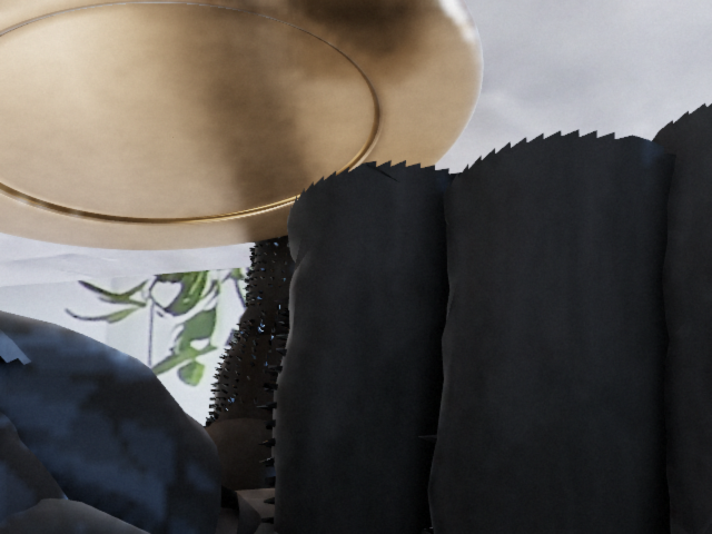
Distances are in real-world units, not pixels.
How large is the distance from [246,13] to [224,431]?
0.061 meters

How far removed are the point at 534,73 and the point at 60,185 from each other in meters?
0.183

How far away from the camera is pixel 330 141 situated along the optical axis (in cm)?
12.1

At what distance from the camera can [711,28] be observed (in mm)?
252

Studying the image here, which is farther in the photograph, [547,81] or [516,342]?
[547,81]

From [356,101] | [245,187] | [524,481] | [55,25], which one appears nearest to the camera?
[524,481]

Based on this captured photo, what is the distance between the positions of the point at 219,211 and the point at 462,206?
84 millimetres

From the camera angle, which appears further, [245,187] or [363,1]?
[245,187]

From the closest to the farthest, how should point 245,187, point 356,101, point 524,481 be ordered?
point 524,481 → point 356,101 → point 245,187

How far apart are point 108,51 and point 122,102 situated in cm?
1.1

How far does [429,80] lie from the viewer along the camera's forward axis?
4.20 inches

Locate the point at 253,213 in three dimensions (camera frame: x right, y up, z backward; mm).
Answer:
(-19, 10, -141)

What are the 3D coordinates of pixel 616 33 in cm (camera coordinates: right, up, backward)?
(8.3, 7.4, -24.7)

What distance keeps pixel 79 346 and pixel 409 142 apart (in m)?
0.075

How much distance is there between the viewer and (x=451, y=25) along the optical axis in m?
0.096

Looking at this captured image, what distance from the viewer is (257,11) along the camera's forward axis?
0.290ft

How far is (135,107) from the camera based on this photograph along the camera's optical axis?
105mm

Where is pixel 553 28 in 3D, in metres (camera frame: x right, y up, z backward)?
(0.061, 0.073, -0.239)

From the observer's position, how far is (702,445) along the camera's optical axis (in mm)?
46

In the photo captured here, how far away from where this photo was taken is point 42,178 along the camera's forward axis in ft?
0.396

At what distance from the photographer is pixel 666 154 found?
0.200 feet

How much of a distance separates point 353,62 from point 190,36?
0.021 meters

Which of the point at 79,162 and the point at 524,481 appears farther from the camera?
the point at 79,162
